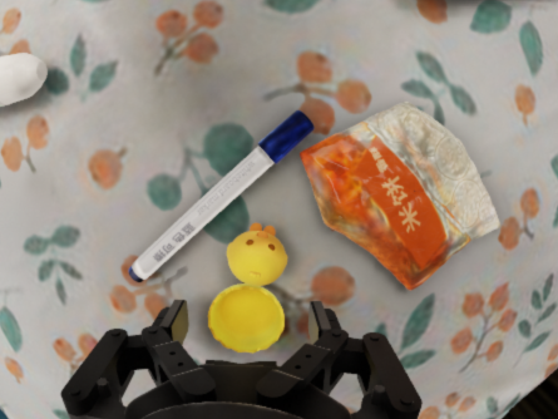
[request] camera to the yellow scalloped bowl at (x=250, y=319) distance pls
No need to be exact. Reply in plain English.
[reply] Roughly 22 centimeters from the viewpoint.
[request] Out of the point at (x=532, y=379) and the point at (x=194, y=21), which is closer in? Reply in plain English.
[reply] The closer one is the point at (x=194, y=21).
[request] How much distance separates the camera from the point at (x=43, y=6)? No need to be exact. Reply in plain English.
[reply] Around 18 centimeters.
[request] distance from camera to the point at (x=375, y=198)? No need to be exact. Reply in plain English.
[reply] Somewhere near 19 centimeters.
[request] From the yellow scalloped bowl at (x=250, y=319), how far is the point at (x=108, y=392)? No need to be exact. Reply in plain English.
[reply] My estimate is 12 centimeters.
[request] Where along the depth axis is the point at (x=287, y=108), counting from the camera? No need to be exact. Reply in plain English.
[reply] Roughly 20 centimeters.
